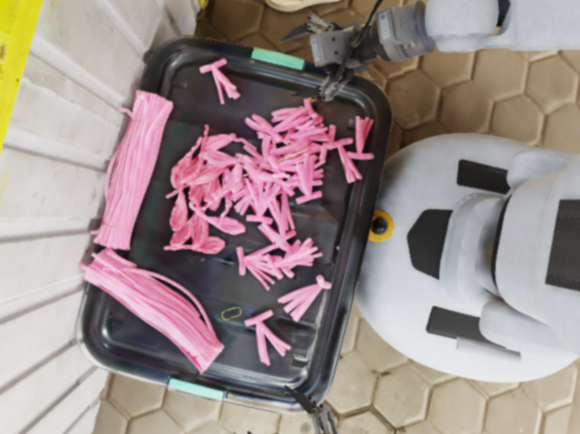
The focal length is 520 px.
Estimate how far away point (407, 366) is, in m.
1.400
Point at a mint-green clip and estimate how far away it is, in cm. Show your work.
Location: (172, 385)
Endpoints: (168, 384), (222, 397)
Size in pixels = √((222 - 168)² + (397 - 384)²) = 56 px
True size ≈ 10.4 cm
Distance = focal length × true size / size in pixels = 520 × 10.4 / 56 = 96.6 cm
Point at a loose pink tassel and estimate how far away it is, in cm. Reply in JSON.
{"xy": [279, 218], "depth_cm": 99.2}
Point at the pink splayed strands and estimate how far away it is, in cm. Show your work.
Location: (350, 178)
Endpoints: (339, 139), (349, 183)
Size in pixels = √((349 - 339)² + (183 - 139)²) = 45 px
True size ≈ 8.8 cm
Distance = focal length × true size / size in pixels = 520 × 8.8 / 45 = 101.7 cm
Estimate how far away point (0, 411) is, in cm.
76.3
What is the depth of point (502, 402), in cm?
139.6
